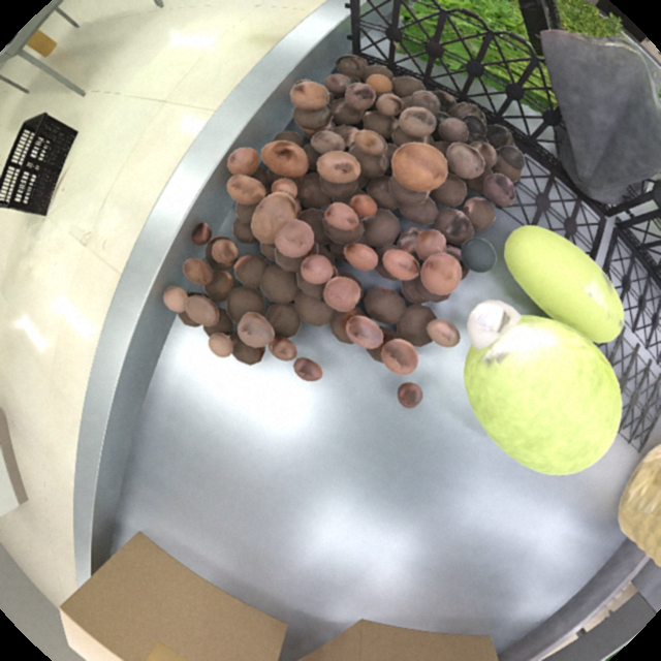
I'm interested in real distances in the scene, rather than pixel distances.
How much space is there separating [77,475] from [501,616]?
0.682 m

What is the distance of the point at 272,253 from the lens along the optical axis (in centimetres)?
25.0

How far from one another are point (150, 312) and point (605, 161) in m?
0.437

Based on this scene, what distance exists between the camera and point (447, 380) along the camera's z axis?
0.264m

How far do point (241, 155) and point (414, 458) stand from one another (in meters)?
0.323

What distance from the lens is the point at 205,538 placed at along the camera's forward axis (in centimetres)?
30.7

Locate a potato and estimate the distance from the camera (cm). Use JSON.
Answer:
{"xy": [248, 329], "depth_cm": 22.6}

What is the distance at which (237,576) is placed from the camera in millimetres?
308

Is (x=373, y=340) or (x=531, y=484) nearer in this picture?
(x=373, y=340)

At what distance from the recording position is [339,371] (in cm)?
27.4

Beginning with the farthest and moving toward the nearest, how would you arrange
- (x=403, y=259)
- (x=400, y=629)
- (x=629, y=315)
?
(x=400, y=629) > (x=629, y=315) > (x=403, y=259)

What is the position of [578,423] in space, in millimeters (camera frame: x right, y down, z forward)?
(163, 61, 141)

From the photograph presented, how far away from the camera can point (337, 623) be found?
29.9 cm

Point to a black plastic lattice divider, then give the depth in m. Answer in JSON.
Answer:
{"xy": [533, 147], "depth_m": 0.229}

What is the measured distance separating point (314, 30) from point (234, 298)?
0.297m

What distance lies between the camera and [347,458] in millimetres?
279

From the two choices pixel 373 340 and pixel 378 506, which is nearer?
pixel 373 340

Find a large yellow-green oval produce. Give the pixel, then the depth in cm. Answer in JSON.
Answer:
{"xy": [513, 392], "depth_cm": 16.5}

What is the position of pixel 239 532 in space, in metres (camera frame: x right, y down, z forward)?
(-0.114, 0.251, 0.300)

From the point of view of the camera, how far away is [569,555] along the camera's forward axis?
0.841ft
